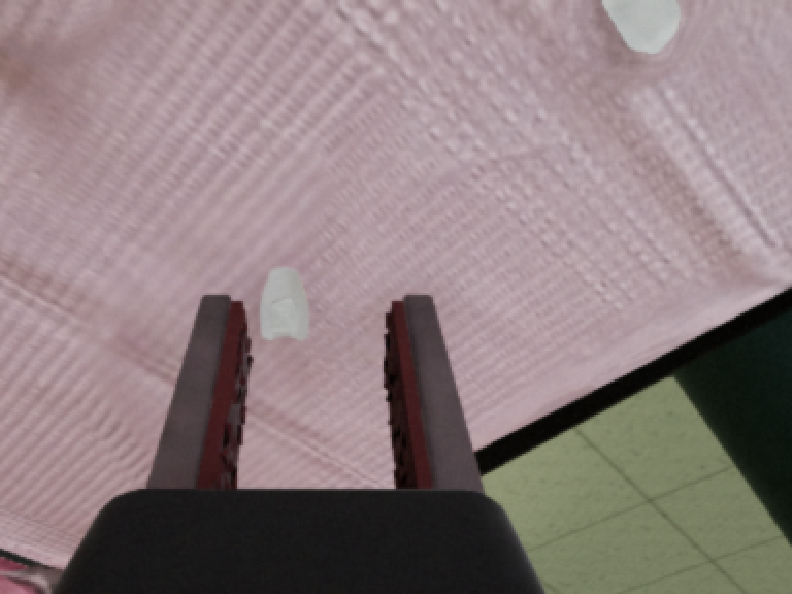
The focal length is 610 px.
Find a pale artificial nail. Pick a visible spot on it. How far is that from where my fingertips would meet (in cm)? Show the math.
Where the fingertips would meet: pixel (317, 333), depth: about 11.6 cm
Pale artificial nail: pixel (279, 289), depth: about 13.2 cm
Forward = object depth - fingertip depth = 13.2 - 11.6 = 1.6 cm
Right of the fingertips: about -0.8 cm
Down from the fingertips: about -0.8 cm
Straight-line distance = sqrt(forward^2 + right^2 + down^2) = sqrt(1.6^2 + (-0.8)^2 + (-0.8)^2) = 2.0 cm
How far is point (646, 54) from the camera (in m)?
0.104
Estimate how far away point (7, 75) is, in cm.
10.5
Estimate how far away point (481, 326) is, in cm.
14.2
